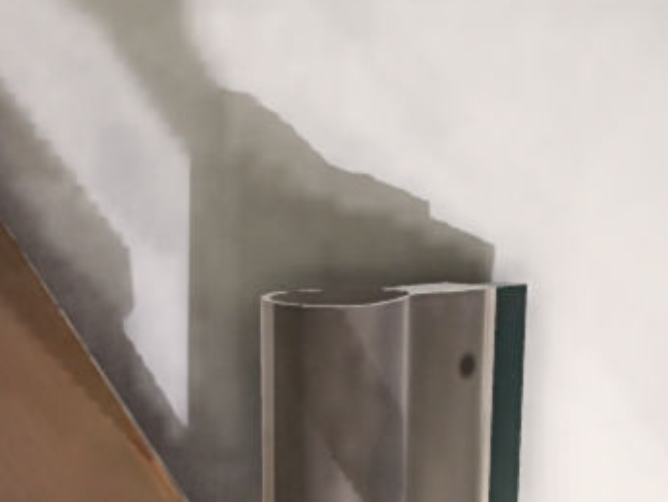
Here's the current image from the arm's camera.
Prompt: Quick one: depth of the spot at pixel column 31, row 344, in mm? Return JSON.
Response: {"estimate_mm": 95}

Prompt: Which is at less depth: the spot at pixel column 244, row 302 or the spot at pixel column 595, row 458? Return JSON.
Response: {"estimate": "spot at pixel column 244, row 302"}

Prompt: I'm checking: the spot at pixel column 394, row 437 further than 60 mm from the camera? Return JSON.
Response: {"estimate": true}

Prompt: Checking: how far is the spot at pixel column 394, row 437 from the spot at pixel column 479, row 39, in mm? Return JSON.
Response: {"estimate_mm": 105}

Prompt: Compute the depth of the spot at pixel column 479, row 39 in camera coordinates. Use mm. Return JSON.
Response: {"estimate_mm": 138}

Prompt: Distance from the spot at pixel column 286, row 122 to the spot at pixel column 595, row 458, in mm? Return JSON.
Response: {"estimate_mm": 143}

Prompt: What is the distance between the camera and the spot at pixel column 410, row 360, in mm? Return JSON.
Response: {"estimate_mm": 106}

